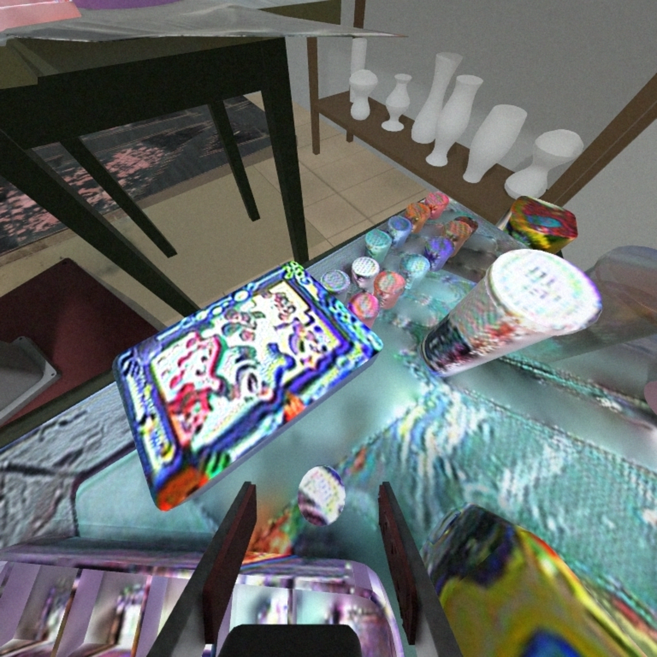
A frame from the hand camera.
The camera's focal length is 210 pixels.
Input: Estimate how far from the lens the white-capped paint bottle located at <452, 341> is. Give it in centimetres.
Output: 15.8cm
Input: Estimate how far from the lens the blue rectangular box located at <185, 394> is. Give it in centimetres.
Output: 16.8cm
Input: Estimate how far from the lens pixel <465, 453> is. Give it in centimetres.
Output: 17.9cm
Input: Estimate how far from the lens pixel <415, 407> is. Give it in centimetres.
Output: 19.5cm
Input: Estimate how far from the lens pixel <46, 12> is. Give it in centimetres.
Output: 22.6cm
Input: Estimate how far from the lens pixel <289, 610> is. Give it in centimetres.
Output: 12.3cm
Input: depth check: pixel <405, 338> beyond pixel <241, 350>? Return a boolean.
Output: true
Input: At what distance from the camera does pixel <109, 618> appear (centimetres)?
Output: 13.4cm
